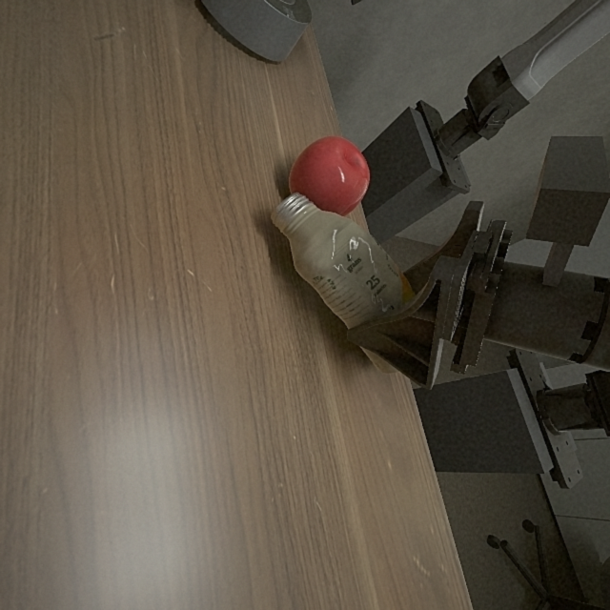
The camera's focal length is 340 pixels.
The distance from point (607,54) to the bottle at (352,280) is 1.56 m.
The distance from the camera to point (607,54) exceeds that to point (546,269) by 0.95 m.
Point (546,269) and point (336,48) sit about 1.02 m from each other.
Of point (437,106) and point (240,386), the shallower in depth is point (240,386).
Comparing how far the bottle at (352,280) and point (336,48) are from the camera, the nearer is the bottle at (352,280).
The extra depth of point (419,204) over point (335,264) is 0.45 m.
Measured point to point, point (437,106) and point (335,264) are 1.25 m apart.
